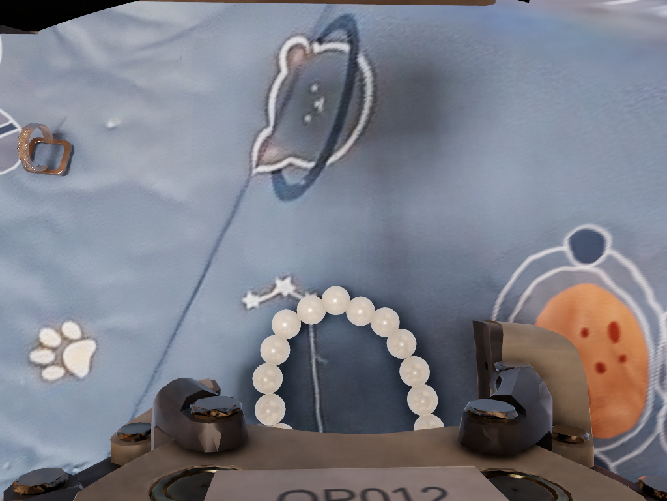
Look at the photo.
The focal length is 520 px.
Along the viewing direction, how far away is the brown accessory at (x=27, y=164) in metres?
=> ~0.185 m.
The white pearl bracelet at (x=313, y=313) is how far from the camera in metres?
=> ~0.173 m.
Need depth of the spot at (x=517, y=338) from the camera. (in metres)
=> ~0.120 m.
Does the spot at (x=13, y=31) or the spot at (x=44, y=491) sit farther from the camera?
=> The spot at (x=44, y=491).
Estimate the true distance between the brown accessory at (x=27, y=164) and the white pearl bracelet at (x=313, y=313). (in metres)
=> ~0.115 m.
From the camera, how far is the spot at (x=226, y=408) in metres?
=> ~0.077 m.
